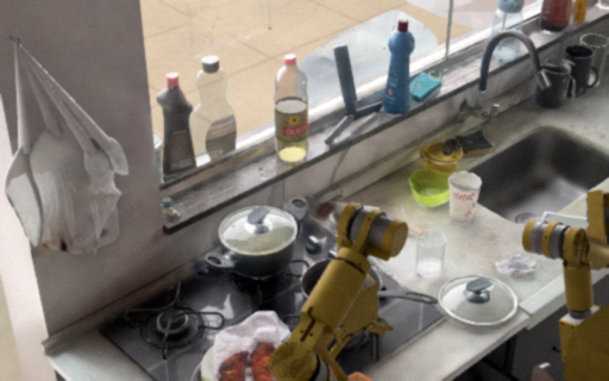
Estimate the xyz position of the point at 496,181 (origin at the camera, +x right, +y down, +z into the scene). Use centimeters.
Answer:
(53.2, -2.5, 286.0)

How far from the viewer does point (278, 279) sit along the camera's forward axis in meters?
2.315

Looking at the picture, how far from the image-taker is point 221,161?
7.879 feet

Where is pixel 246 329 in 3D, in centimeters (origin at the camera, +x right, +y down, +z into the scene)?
(-11.5, 27.7, 206.1)

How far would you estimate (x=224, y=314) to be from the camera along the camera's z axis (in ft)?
7.305

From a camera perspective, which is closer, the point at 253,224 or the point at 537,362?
the point at 253,224

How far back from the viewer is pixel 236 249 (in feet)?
7.184

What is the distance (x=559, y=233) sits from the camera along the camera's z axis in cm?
188.8

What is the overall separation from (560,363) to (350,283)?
1.077m

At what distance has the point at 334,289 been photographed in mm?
1634

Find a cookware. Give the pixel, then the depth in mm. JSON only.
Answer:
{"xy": [267, 238], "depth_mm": 2196}

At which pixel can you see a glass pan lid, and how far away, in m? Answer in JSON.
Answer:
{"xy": [491, 303], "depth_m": 2.223}

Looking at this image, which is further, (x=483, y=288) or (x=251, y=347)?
(x=483, y=288)

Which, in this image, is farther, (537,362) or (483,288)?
(537,362)

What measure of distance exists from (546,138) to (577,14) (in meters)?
0.425

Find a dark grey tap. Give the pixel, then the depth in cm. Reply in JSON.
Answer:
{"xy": [525, 39], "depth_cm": 247.4}

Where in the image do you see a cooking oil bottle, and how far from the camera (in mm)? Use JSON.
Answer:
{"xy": [287, 86], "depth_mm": 2331}

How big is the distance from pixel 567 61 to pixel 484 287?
3.379 feet

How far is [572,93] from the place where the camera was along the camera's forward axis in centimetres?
292.3

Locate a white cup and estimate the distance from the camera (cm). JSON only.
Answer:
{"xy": [462, 187], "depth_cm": 252.3}

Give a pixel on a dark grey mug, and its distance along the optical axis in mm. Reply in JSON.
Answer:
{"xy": [559, 70], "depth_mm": 2989}

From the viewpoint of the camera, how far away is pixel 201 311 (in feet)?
7.338

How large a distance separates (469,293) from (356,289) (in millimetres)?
647
